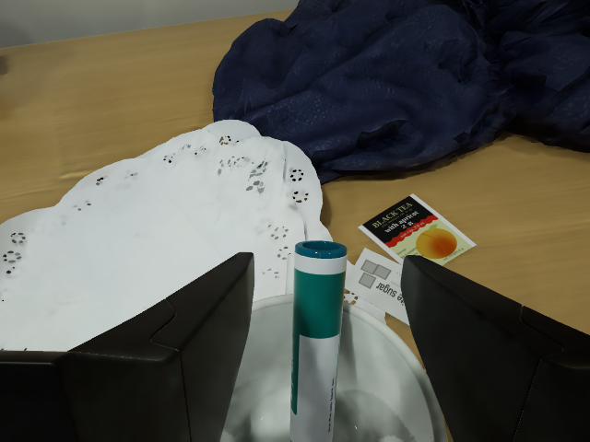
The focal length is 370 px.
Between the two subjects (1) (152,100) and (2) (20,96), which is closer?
(1) (152,100)

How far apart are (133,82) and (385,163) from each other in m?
0.362

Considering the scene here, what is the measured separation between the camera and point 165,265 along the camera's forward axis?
0.891 feet

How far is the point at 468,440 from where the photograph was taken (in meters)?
0.071

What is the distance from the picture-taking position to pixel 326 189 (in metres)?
0.323

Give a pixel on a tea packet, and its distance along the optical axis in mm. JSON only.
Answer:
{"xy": [399, 233], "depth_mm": 280}

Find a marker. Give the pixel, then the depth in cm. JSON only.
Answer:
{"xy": [312, 299], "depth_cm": 13.1}

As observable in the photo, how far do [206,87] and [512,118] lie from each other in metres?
0.337

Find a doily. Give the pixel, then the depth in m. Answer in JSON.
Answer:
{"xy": [294, 153], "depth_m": 0.292}

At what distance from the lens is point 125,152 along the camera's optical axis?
0.383m

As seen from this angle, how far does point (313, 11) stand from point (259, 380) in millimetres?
451

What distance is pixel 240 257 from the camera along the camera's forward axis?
96 millimetres

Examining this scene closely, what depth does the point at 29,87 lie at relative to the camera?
50.0 centimetres

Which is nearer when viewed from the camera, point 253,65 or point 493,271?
point 493,271

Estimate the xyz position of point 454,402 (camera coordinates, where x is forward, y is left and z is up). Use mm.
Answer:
(76, -32, -37)

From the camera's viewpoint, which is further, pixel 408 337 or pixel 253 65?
pixel 253 65

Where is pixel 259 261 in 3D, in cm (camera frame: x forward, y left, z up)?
(26.5, 2.5, -2.9)

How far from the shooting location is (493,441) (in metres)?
0.064

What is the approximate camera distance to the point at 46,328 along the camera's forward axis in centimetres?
24.0

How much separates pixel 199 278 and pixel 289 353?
11.1cm
